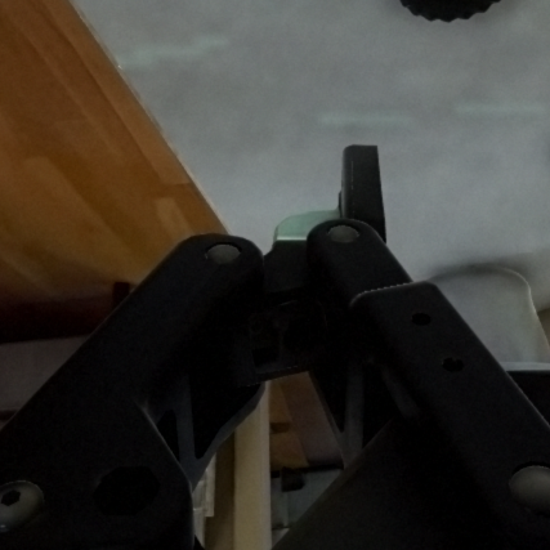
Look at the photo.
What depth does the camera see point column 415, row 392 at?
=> 0.083 m.
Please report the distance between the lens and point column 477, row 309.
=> 0.380 m.
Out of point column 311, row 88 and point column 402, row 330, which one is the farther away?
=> Point column 311, row 88.
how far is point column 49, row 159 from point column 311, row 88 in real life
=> 1.298 m.
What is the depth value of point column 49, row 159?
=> 1.458 m.
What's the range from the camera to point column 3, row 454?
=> 0.084 m.
